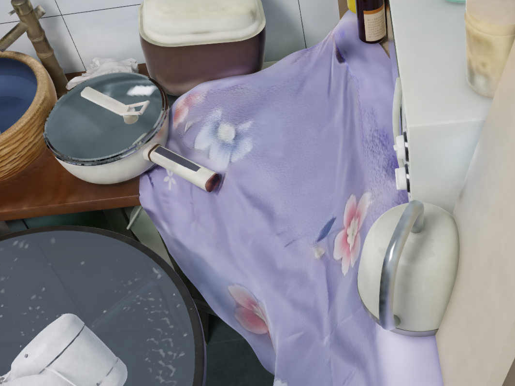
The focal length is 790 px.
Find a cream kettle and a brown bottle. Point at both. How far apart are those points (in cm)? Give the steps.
Cream kettle: pixel (391, 259), depth ~ 111.6 cm
Brown bottle: pixel (375, 21), depth ~ 168.2 cm
Difference in the image plane ~ 46.0 cm
Depth difference = 168.2 - 111.6 = 56.6 cm
Distance = sqrt(difference in the image plane**2 + depth difference**2) = sqrt(46.0**2 + 56.6**2) = 72.9 cm
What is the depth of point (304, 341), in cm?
154.2
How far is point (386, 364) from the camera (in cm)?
122.9
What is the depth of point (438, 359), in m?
1.22
